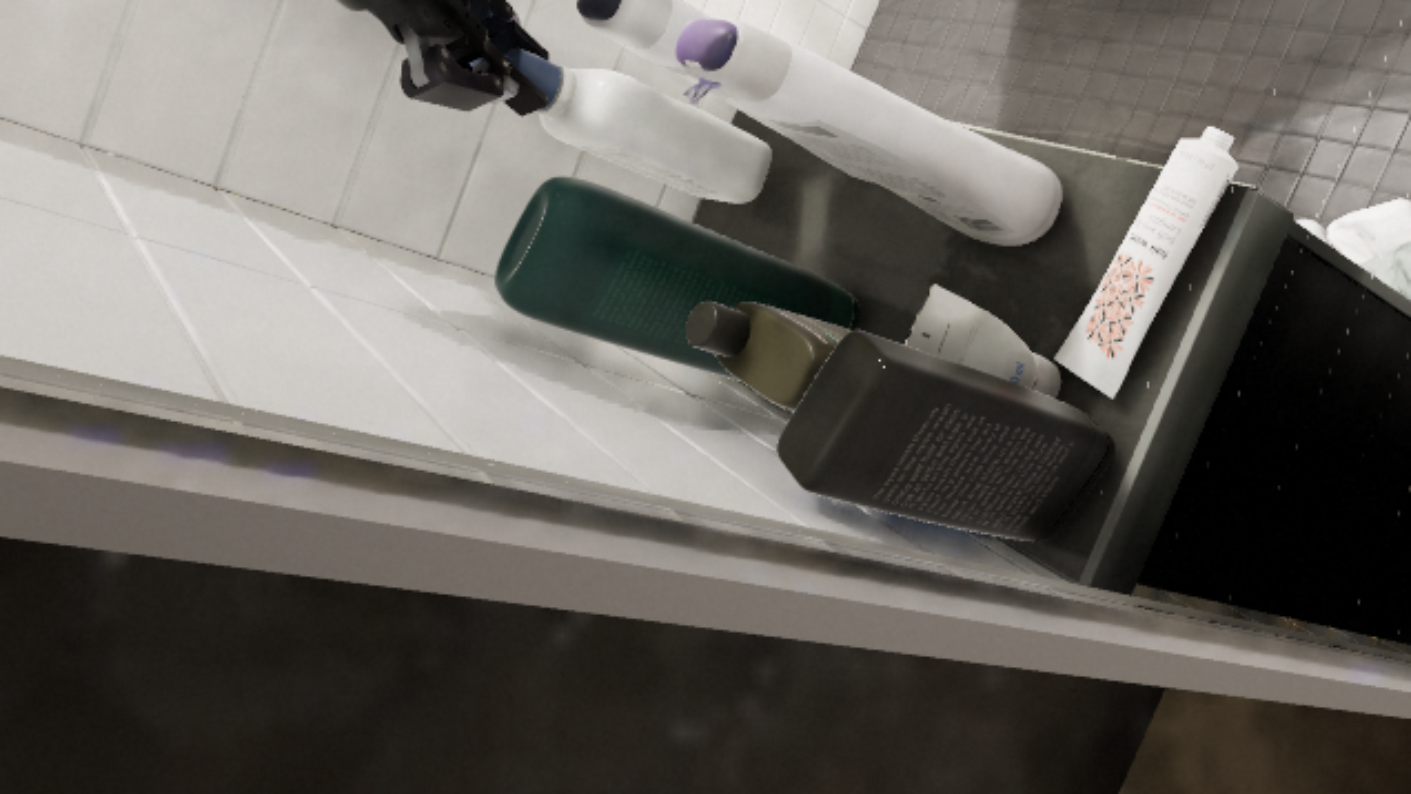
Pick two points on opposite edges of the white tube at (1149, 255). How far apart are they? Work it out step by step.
True size ≈ 13.5 cm
Endpoints: (1083, 378), (1217, 130)
Size in the image = √((1217 - 1083)² + (378 - 130)²) = 282 px
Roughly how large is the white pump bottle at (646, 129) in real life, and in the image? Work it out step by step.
True size ≈ 14.3 cm
Endpoints: (572, 98), (765, 181)
Size in the image = √((765 - 572)² + (181 - 98)²) = 210 px
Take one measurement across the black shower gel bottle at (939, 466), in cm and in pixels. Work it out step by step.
True size ≈ 7.3 cm
Endpoints: (921, 520), (972, 368)
Size in the image = √((972 - 921)² + (520 - 368)²) = 160 px
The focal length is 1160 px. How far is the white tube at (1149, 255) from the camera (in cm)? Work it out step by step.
Depth = focal length × true size / size in the image = 1160 × 13.5 / 282 = 55.5 cm
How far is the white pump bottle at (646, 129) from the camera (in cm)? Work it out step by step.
Depth = focal length × true size / size in the image = 1160 × 14.3 / 210 = 79.0 cm
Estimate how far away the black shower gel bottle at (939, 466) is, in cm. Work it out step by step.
Depth = focal length × true size / size in the image = 1160 × 7.3 / 160 = 52.9 cm
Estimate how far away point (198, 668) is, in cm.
80.6
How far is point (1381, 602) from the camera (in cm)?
77.3
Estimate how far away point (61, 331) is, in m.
0.325
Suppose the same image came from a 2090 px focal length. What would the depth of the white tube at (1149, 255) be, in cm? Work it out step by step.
Depth = focal length × true size / size in the image = 2090 × 13.5 / 282 = 100.1 cm
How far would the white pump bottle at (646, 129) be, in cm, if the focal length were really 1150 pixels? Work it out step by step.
Depth = focal length × true size / size in the image = 1150 × 14.3 / 210 = 78.3 cm
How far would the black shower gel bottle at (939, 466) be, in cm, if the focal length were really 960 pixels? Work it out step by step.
Depth = focal length × true size / size in the image = 960 × 7.3 / 160 = 43.8 cm
